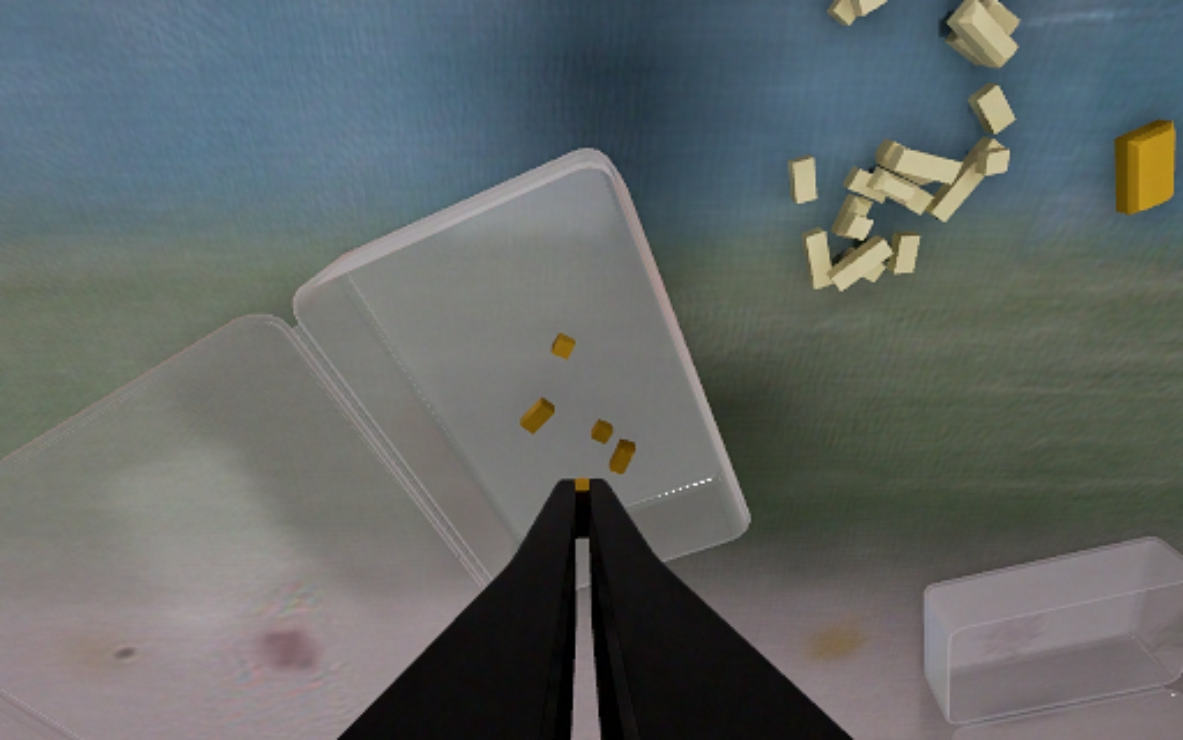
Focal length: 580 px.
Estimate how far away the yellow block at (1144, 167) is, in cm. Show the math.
True span ~ 1.7 cm
Edge pixels: (1144, 124), (1144, 210)
Span in pixels = 210 - 124 = 86 px
Distance = focal length * true span / span in pixels = 580 * 1.7 / 86 = 11.5 cm
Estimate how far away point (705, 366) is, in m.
0.139
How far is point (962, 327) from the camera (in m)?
0.136
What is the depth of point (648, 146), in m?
0.113
